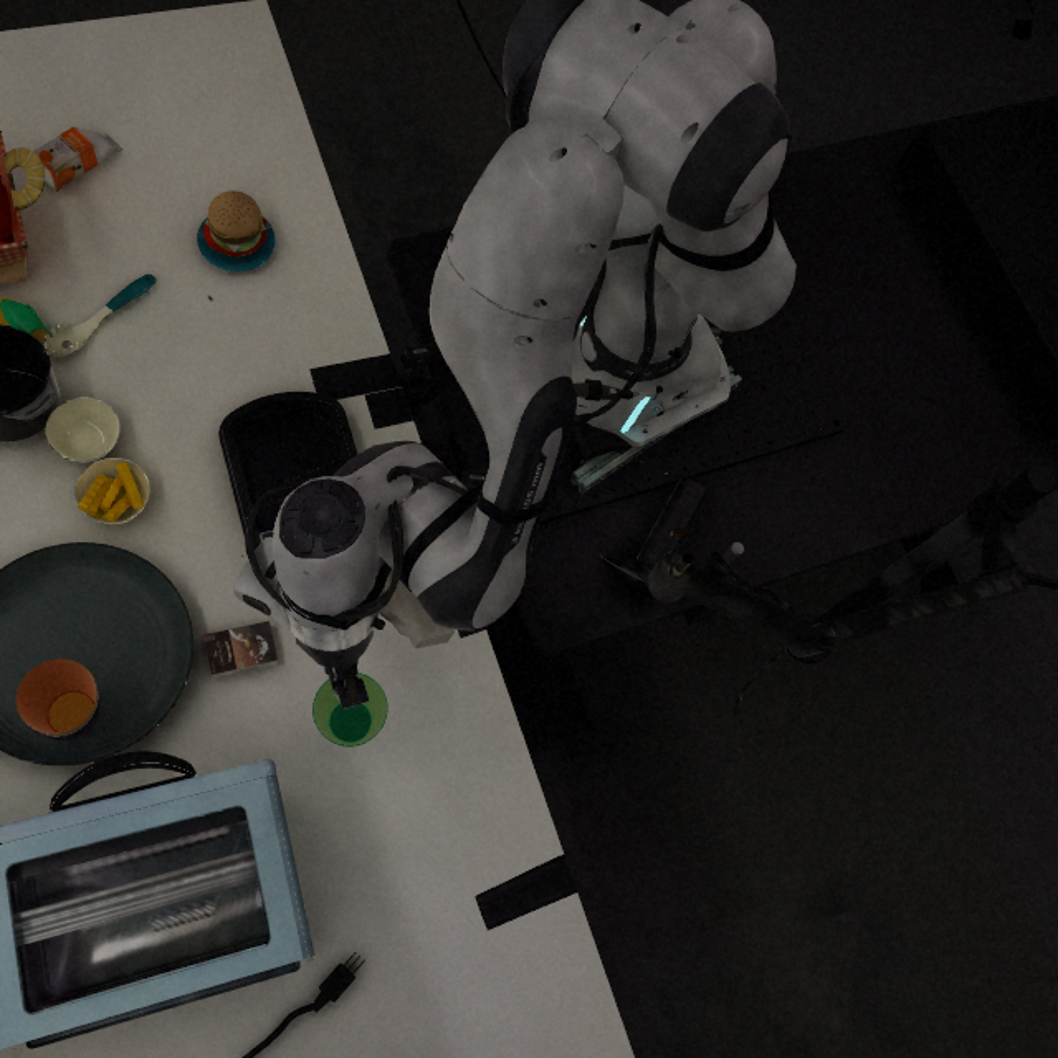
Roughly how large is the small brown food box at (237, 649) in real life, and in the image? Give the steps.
Real size ≈ 7.3 cm
Edges: (208, 656), (274, 642)
Size in pixels = √((274 − 208)² + (656 − 642)²) = 67 px
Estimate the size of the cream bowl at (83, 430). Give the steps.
Real size ≈ 7.8 cm
Edges: (67, 459), (97, 400)
Size in pixels = √((97 − 67)² + (459 − 400)²) = 66 px
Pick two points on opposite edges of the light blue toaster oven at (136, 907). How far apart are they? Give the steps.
Real size ≈ 23.0 cm
Edges: (105, 757), (159, 1011)
Size in pixels = √((159 − 105)² + (1011 − 757)²) = 260 px
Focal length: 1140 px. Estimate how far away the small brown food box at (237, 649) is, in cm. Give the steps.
Depth = focal length × real size / size in pixels = 1140 × 7.3 / 67 = 124.2 cm
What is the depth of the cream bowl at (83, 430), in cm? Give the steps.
Depth = focal length × real size / size in pixels = 1140 × 7.8 / 66 = 134.7 cm
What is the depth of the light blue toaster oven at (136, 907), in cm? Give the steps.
Depth = focal length × real size / size in pixels = 1140 × 23.0 / 260 = 100.8 cm
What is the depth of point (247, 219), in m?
1.442
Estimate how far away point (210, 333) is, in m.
1.449
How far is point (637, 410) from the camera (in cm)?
135.3
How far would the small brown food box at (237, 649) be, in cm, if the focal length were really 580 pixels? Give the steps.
Depth = focal length × real size / size in pixels = 580 × 7.3 / 67 = 63.2 cm
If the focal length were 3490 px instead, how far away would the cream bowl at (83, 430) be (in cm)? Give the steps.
Depth = focal length × real size / size in pixels = 3490 × 7.8 / 66 = 412.5 cm
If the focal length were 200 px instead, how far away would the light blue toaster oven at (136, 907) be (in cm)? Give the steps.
Depth = focal length × real size / size in pixels = 200 × 23.0 / 260 = 17.7 cm
